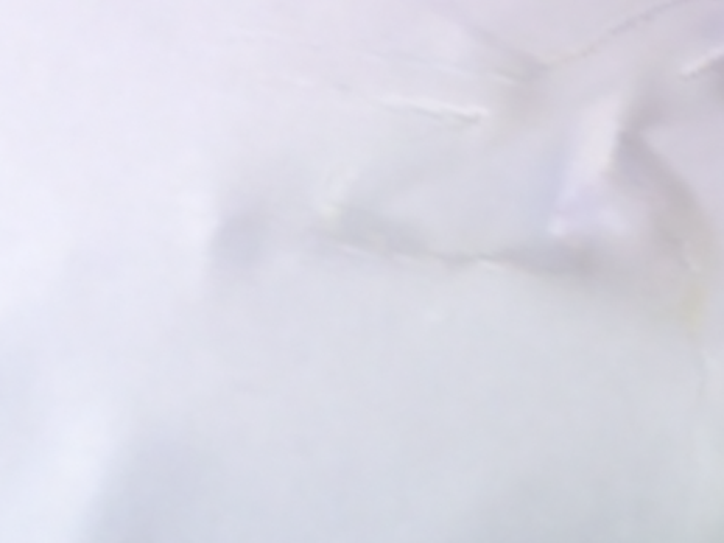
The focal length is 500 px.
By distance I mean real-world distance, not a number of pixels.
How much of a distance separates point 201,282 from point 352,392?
39mm

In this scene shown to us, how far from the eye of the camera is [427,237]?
105 millimetres

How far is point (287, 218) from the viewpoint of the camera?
0.361 ft

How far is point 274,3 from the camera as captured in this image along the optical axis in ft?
0.366

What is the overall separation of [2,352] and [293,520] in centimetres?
7.0

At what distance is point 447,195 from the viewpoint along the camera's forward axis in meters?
0.104

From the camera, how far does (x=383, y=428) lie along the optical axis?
4.16 inches

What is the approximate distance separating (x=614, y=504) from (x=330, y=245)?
79 millimetres

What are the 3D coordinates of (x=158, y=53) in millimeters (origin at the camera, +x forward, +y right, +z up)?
(116, -41, 48)

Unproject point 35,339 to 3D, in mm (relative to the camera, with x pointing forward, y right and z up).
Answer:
(119, -64, -13)

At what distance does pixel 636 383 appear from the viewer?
9.6 centimetres

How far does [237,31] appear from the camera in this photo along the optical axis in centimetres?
11.3

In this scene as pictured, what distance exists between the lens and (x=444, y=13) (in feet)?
0.344

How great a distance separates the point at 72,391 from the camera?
11.7 centimetres

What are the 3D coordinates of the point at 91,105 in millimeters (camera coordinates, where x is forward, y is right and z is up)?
(118, -55, 37)
